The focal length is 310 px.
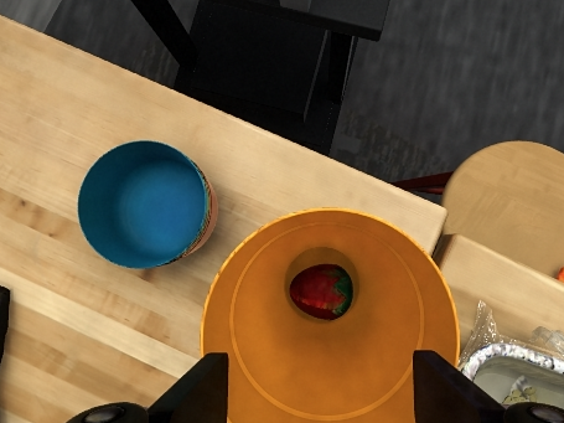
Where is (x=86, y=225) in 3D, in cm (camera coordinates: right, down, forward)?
(-17.6, 1.3, 30.8)

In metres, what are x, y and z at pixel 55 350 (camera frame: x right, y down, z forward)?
(-0.242, 0.152, 0.365)

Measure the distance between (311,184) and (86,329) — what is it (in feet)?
0.966

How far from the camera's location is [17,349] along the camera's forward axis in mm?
370

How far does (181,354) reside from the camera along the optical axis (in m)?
0.349

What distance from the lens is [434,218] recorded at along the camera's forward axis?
1.089ft

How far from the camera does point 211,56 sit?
48.31 inches

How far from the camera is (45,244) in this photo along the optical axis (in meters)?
0.380

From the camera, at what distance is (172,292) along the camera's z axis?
0.357 m

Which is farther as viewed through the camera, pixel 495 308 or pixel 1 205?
pixel 1 205

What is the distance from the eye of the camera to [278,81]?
118.7cm

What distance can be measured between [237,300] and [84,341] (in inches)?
11.95

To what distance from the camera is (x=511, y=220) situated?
0.537 meters

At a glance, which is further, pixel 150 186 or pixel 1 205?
pixel 1 205

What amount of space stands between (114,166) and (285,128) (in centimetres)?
99.2

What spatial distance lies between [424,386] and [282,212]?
0.282 m

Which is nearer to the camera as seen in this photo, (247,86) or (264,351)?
(264,351)

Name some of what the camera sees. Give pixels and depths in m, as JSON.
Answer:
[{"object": "blue plastic bowl", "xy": [125, 187], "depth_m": 0.350}]
